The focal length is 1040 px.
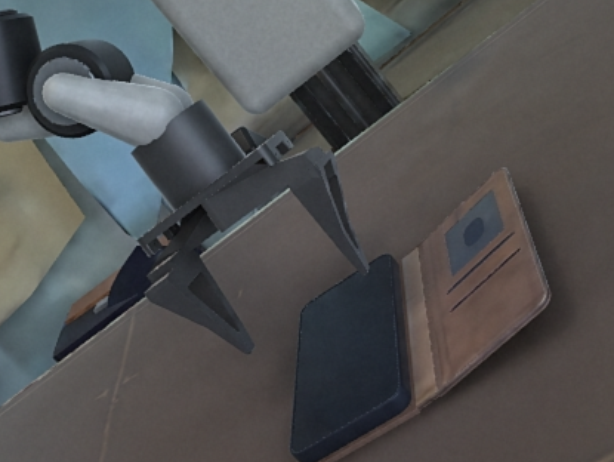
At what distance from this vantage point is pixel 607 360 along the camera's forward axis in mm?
503

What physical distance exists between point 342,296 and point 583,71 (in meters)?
0.247

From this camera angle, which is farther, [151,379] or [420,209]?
[151,379]

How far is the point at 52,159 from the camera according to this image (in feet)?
6.419

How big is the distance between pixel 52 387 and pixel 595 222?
0.610 meters

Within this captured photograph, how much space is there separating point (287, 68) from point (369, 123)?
0.615 feet

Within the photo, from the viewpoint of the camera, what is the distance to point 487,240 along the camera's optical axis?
63.3cm

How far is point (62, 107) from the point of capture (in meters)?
0.605

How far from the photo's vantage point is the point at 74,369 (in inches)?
39.98

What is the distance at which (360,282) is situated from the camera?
0.707 meters

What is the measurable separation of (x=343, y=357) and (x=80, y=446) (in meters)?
0.314

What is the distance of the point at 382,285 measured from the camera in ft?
2.238

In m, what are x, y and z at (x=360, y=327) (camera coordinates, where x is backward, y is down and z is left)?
(-0.657, 0.061, -0.033)

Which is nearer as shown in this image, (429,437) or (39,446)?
(429,437)

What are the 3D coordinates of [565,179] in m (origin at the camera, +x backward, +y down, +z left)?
(-0.662, -0.032, -0.162)

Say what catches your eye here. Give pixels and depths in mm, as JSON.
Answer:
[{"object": "smartphone", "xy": [469, 292], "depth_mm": 608}]

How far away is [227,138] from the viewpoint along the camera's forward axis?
63.3 cm

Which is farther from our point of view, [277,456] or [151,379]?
[151,379]
